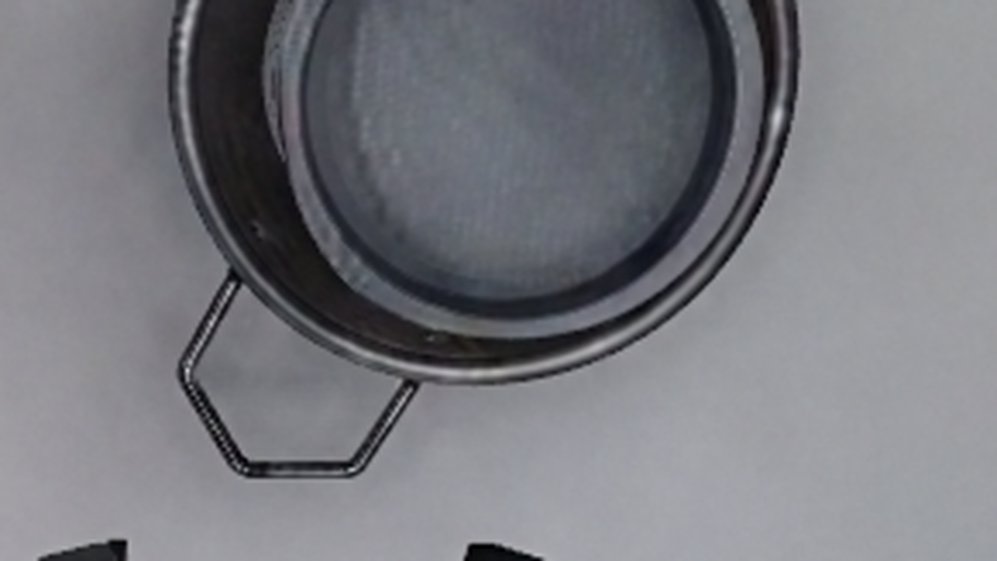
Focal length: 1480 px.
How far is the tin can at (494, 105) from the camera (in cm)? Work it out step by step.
Real span ≈ 6.7 cm
Opposite edges: (289, 180), (752, 11)
Span in pixels = sqrt((752 - 289)^2 + (180 - 11)^2) = 493 px
Distance from the camera = focal length * real span / span in pixels = 1480 * 6.7 / 493 = 20.1 cm
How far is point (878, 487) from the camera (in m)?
0.280
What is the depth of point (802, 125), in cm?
26.5
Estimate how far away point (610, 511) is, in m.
0.281
